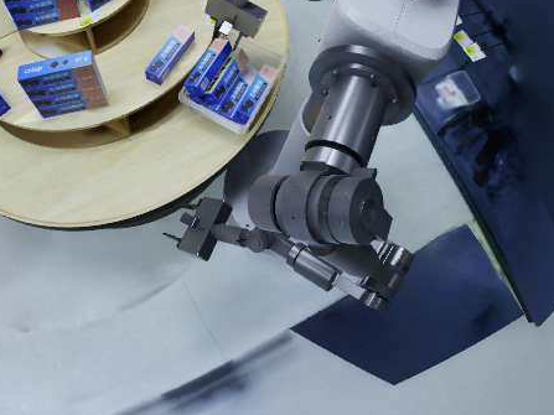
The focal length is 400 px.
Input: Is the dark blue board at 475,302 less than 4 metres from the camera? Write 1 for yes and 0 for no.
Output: 1
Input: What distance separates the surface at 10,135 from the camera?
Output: 1.182 metres
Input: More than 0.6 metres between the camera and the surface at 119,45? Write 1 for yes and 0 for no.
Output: 1
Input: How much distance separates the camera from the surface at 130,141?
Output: 1.254 metres
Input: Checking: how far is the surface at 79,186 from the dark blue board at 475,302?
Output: 1.879 metres
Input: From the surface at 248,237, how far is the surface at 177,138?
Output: 0.509 metres
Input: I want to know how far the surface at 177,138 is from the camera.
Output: 1.284 metres
